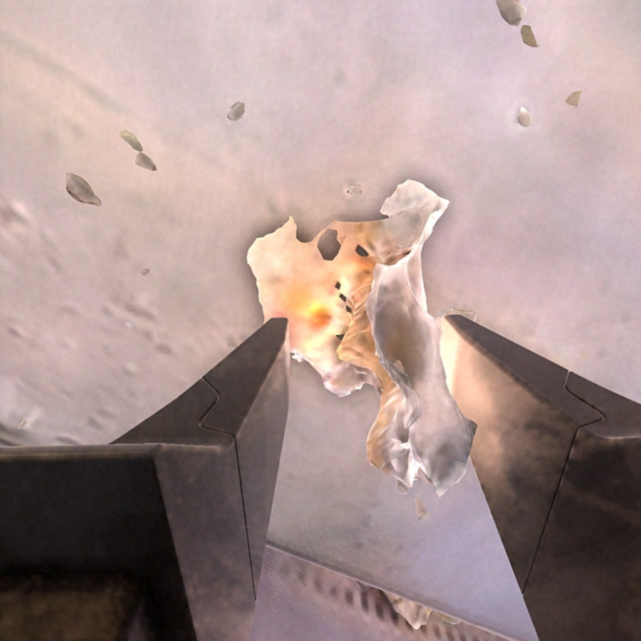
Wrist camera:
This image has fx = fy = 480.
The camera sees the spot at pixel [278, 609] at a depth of 39 centimetres.
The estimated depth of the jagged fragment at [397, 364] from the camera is 9 centimetres.
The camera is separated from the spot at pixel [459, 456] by 8 centimetres.
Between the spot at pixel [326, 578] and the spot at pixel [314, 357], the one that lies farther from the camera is the spot at pixel [326, 578].
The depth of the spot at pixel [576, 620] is 7 centimetres.
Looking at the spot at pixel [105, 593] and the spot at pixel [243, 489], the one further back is the spot at pixel [243, 489].
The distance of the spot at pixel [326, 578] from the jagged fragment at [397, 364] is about 42 centimetres.
